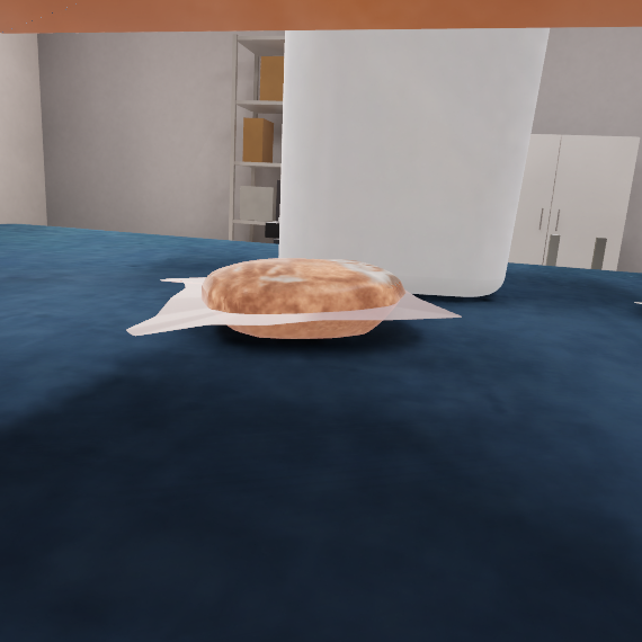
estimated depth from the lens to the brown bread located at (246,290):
18.3 cm.
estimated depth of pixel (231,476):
10.4 cm.
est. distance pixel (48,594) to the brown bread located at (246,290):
12.0 cm.
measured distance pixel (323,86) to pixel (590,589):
24.8 cm.
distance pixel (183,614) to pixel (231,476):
3.5 cm.
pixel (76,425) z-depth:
12.1 cm.
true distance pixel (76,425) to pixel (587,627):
10.4 cm.
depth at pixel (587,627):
7.3 cm.
